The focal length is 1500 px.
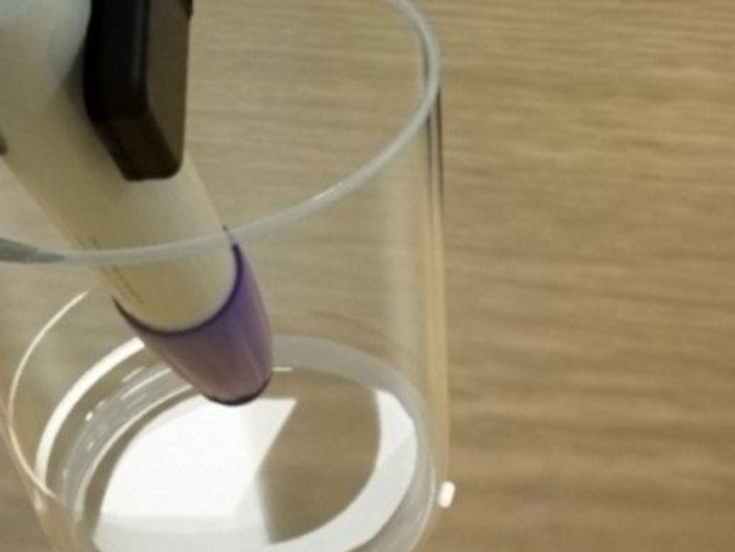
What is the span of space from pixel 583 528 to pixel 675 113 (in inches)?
5.15

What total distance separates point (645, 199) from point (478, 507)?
9.6cm

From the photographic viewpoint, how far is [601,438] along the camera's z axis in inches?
10.91

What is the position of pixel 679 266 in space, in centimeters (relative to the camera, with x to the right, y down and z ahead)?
(6.5, -0.2, 31.3)

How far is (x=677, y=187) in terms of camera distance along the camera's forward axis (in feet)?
1.096

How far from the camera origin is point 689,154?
343 millimetres

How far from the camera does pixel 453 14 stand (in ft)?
1.320

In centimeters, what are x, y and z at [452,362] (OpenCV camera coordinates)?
(1.7, 1.7, 29.7)

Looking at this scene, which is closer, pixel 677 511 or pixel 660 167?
pixel 677 511

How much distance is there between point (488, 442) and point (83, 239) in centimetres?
11.0

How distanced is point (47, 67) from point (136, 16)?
11mm

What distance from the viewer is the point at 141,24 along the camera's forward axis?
15.8 cm

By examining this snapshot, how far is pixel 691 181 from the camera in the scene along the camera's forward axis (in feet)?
1.100

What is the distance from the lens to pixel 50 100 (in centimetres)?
16.0

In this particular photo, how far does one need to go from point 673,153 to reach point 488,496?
0.368ft

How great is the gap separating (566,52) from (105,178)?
0.225 m

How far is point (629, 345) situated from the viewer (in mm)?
296

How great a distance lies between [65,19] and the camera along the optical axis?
154mm

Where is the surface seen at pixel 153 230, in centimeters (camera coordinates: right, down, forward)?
(-2.8, -0.6, 19.4)
